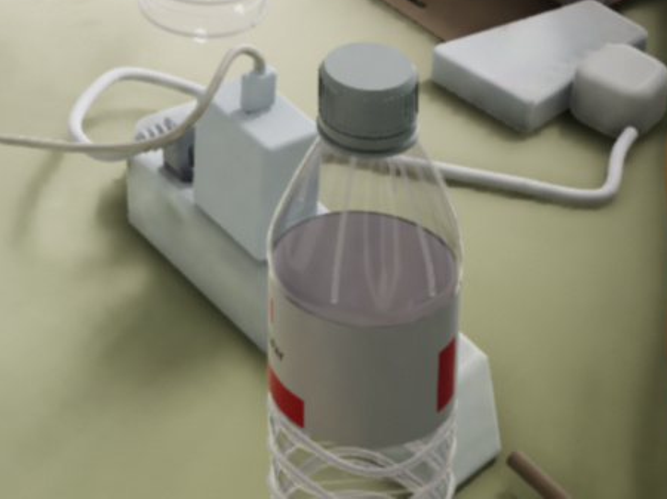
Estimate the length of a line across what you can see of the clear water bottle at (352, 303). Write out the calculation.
True span ≈ 6.2 cm
Edge pixels: (268, 303), (460, 303)
Span in the image = 460 - 268 = 192 px
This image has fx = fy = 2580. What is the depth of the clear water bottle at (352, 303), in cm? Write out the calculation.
Depth = focal length · true span / span in the image = 2580 · 6.2 / 192 = 83.3 cm
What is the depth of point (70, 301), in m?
1.072
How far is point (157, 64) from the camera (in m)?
1.225
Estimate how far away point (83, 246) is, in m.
1.104
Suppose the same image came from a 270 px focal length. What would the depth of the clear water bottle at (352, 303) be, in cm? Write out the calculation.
Depth = focal length · true span / span in the image = 270 · 6.2 / 192 = 8.7 cm
